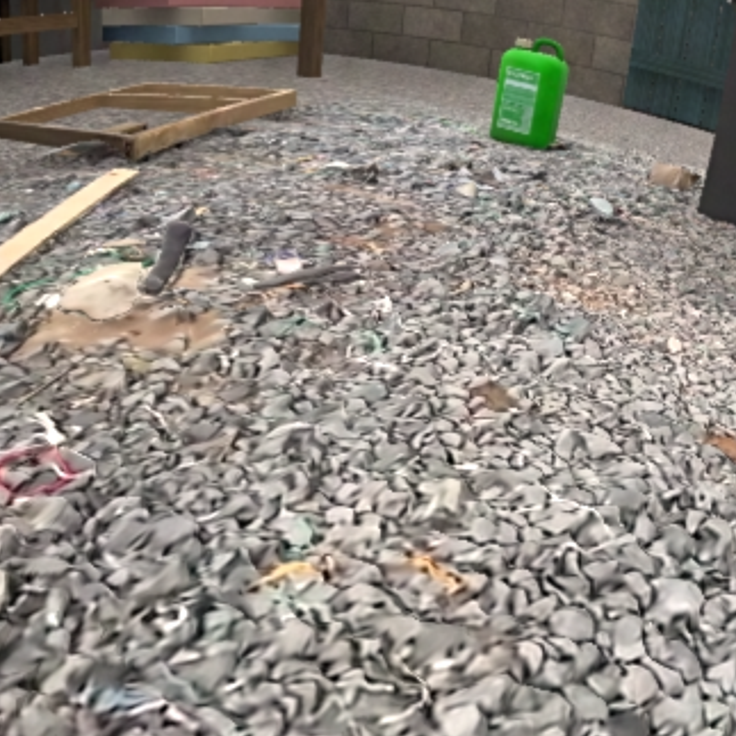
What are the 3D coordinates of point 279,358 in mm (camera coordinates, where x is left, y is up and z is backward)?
(75, 8, -590)

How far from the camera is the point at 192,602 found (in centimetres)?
35.1

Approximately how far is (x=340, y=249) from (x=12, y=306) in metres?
0.40

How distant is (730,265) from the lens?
3.343ft

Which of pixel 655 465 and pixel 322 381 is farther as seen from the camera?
pixel 322 381

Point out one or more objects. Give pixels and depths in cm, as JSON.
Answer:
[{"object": "green plastic jerrycan", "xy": [538, 85], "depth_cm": 167.8}]

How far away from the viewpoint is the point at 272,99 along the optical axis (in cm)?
192.1

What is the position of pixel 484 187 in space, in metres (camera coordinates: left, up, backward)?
(-0.205, 0.314, -1.190)

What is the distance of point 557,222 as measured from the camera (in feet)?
3.44

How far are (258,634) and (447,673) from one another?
9.9 cm

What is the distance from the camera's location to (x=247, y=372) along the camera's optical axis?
0.57m

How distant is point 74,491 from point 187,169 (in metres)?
0.98

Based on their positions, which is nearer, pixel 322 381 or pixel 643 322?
pixel 322 381

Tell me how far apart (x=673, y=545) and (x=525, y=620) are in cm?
12.7

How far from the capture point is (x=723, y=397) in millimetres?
608

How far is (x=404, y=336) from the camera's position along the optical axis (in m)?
0.64

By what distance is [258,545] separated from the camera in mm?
396
